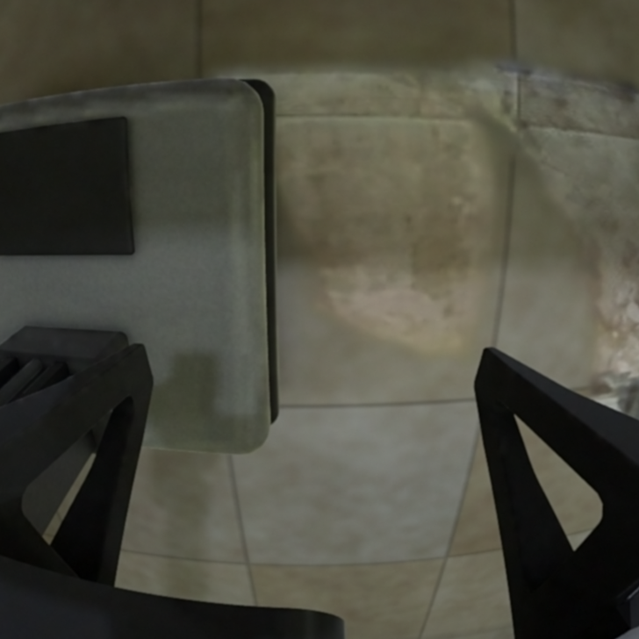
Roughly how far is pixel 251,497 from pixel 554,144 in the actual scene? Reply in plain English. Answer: Somewhere around 82.9 cm.
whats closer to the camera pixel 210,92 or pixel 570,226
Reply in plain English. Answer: That's pixel 210,92.
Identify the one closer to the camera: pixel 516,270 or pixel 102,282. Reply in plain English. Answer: Pretty sure it's pixel 102,282.
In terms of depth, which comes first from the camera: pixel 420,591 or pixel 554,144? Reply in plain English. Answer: It's pixel 554,144.
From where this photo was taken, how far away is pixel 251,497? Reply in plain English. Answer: 84.4 cm, roughly.
